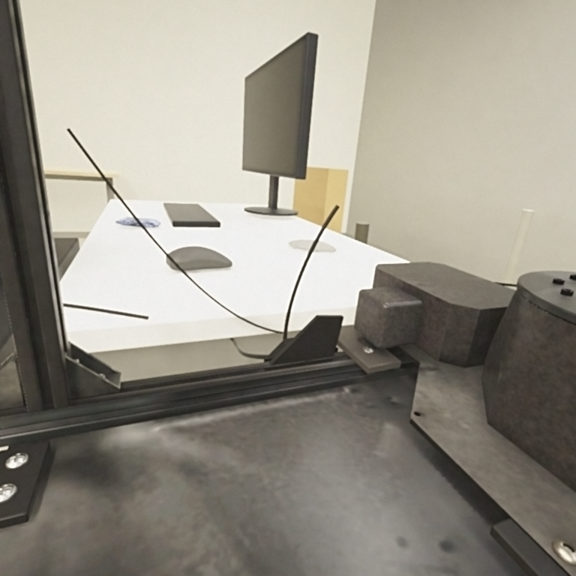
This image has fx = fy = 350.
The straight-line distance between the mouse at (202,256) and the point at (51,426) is 402 mm.
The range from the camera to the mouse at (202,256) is 586 mm.
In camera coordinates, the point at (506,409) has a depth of 183 mm.
